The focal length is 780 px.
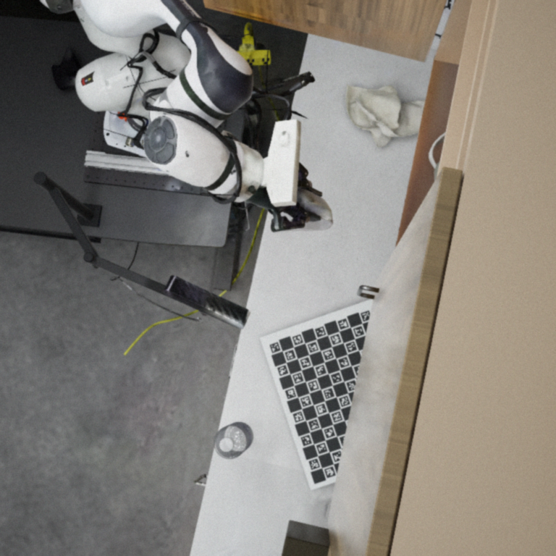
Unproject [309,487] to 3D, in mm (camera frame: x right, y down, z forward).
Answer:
(77, 513, 1913)

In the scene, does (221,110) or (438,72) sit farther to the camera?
(438,72)

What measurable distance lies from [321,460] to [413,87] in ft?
3.233

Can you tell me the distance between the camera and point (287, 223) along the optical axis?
128.4 cm

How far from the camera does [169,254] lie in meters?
2.892

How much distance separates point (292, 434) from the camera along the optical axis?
6.320 ft

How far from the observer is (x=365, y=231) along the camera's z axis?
6.545 ft

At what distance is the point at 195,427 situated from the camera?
2.800 m

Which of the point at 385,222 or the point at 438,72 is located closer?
the point at 438,72

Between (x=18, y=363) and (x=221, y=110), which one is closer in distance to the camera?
(x=221, y=110)

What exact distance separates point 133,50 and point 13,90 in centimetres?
67.9

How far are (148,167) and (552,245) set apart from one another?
1467 millimetres

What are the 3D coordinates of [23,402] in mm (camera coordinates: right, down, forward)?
(-926, 452, 2841)

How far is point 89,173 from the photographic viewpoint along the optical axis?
80.85 inches

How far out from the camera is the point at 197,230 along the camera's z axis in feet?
6.666

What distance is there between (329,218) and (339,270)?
620 millimetres

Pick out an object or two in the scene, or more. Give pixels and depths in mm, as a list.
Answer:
- cream cloth (384,121): 1988 mm
- plastic water bottle (234,431): 1692 mm

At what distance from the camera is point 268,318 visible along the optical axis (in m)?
1.975
